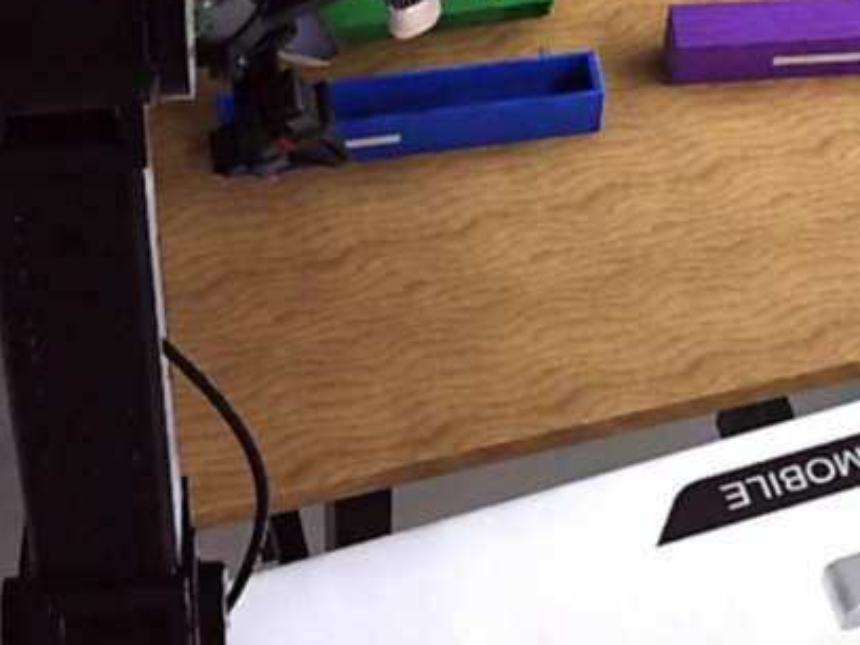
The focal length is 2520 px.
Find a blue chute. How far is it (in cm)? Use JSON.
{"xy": [511, 110], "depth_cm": 125.5}
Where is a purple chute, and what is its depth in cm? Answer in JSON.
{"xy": [721, 36], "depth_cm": 129.4}
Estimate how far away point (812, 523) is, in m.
1.131
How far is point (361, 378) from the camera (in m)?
1.186
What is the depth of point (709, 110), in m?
1.307
